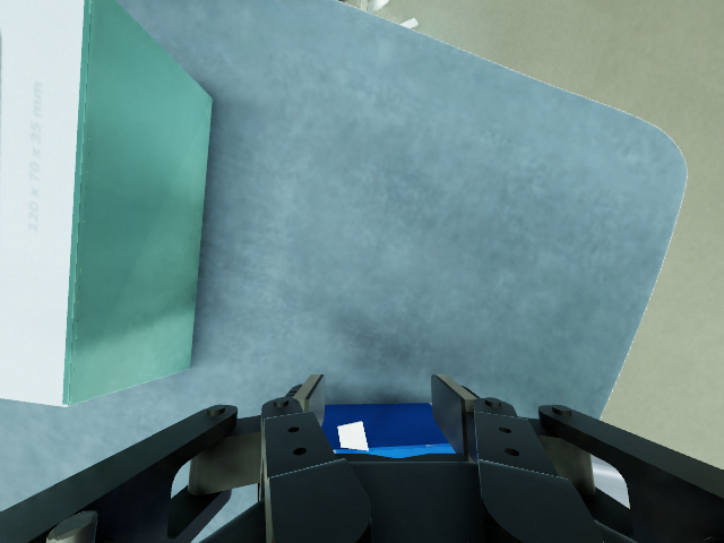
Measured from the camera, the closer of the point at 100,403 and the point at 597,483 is the point at 100,403.
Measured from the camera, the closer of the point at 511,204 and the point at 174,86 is the point at 174,86.
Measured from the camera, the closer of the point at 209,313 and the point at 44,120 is the point at 44,120.
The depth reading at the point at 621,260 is 16.4 cm.
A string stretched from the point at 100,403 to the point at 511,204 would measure 32.2 cm.
